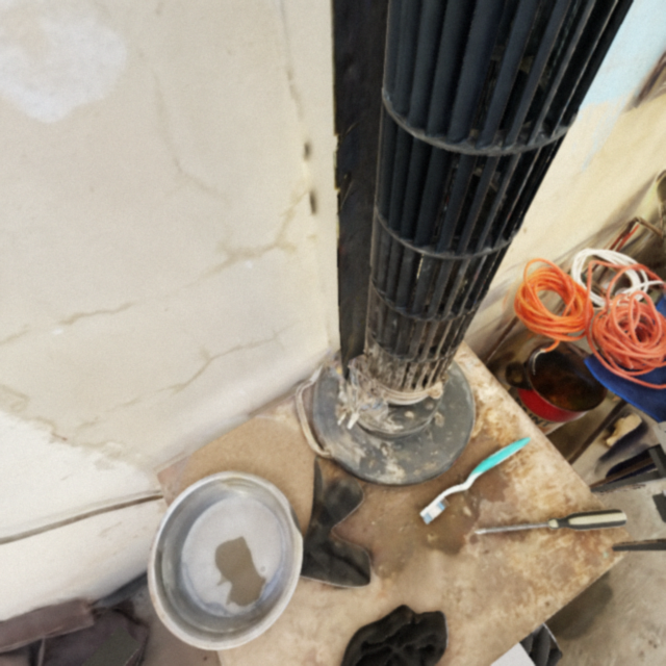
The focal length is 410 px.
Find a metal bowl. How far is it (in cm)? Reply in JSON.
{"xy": [205, 579], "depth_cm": 51.6}
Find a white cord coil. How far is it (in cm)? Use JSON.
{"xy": [575, 274], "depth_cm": 90.7}
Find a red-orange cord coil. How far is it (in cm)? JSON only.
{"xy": [605, 331], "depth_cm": 76.7}
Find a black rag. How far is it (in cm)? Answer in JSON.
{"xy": [325, 554], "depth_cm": 50.4}
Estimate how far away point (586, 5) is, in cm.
13.4
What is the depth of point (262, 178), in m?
0.379
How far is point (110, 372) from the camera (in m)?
0.463
